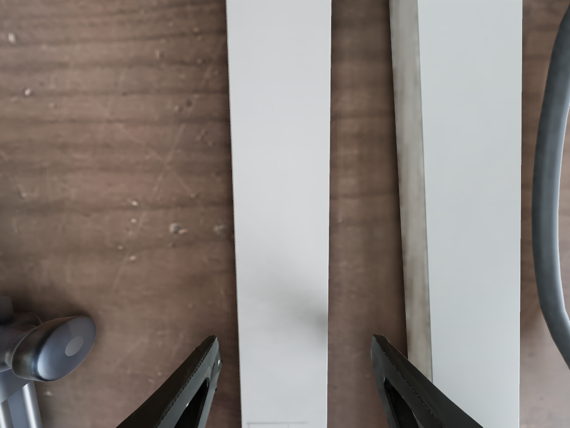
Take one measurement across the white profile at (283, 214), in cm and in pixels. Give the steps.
Real span: about 4.1 cm
Opposite edges: (233, 214), (328, 214)
Span in pixels = 328 - 233 = 95 px
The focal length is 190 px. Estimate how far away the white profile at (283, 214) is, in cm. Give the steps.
Depth = focal length * real span / span in pixels = 190 * 4.1 / 95 = 8.2 cm
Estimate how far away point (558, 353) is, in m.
0.109
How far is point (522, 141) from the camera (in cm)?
9.7
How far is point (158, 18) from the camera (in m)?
0.092
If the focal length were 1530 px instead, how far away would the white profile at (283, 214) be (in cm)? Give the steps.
Depth = focal length * real span / span in pixels = 1530 * 4.1 / 95 = 66.0 cm
